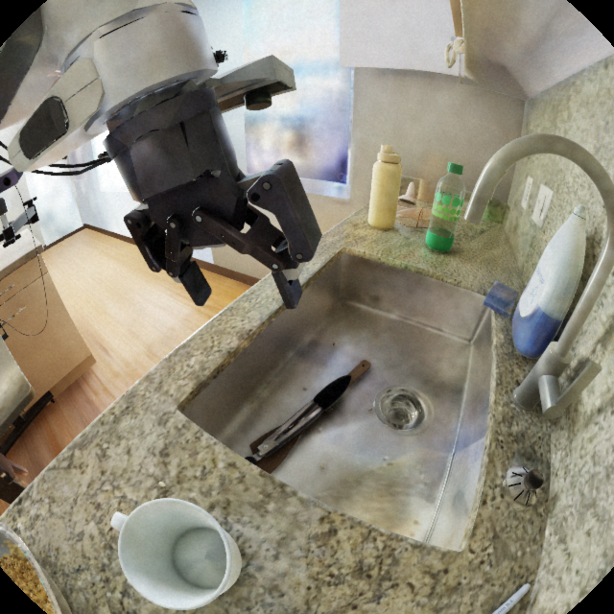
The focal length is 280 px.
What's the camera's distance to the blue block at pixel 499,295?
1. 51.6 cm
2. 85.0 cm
1. 51.6 cm
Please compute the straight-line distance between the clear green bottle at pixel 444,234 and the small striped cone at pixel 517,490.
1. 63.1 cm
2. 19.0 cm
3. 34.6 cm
1. 63.1 cm
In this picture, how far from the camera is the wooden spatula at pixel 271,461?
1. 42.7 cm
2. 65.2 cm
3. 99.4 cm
1. 42.7 cm
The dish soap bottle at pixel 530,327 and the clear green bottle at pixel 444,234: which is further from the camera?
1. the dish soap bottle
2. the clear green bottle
2. the clear green bottle
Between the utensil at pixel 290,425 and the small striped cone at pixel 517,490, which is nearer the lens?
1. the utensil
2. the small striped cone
2. the small striped cone
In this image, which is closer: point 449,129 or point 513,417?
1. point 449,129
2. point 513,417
2. point 513,417
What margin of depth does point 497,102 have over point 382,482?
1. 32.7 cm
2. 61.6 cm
1. 32.7 cm
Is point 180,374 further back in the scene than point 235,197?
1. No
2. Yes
2. Yes
